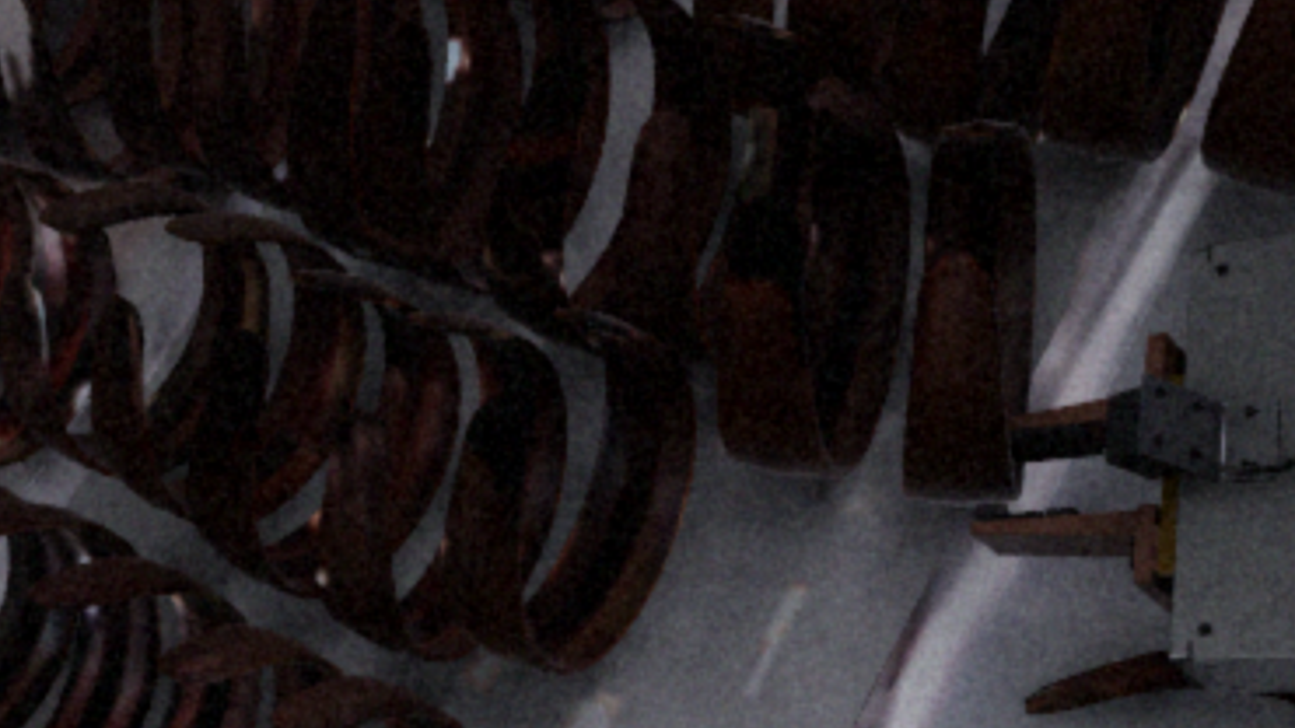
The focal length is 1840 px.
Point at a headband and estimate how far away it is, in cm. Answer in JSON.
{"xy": [992, 243], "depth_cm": 72.6}
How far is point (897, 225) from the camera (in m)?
0.742
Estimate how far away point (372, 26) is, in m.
0.875
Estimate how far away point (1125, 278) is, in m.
0.756
